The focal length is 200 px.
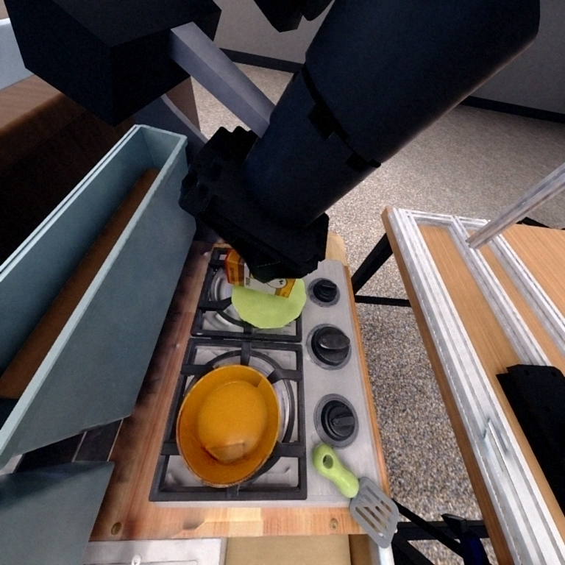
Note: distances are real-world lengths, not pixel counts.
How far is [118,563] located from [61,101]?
18.44 inches

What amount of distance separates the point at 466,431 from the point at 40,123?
1.993 feet

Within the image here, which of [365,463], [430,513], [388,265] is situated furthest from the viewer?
[388,265]

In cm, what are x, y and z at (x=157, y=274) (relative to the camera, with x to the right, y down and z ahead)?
(-11.4, -0.7, 18.4)

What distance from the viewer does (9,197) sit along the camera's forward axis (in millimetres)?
215

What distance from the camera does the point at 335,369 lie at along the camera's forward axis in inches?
9.63

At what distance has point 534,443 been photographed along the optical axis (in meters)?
0.24

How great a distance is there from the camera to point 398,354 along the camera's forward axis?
0.83m

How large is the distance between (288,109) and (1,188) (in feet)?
1.04

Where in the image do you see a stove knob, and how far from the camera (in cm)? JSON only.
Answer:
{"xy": [325, 293], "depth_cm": 28.4}

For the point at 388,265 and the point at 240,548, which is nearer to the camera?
the point at 240,548

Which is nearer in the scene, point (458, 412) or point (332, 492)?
point (332, 492)

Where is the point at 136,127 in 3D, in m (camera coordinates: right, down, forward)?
(-0.138, -0.146, 0.190)

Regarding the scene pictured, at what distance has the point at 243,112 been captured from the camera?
0.306ft

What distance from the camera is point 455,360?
265mm

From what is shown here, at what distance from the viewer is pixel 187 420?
0.566 feet

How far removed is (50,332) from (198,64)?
0.16m

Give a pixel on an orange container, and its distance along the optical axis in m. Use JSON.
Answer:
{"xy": [243, 409], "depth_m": 0.196}

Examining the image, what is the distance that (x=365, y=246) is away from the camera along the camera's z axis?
3.731ft
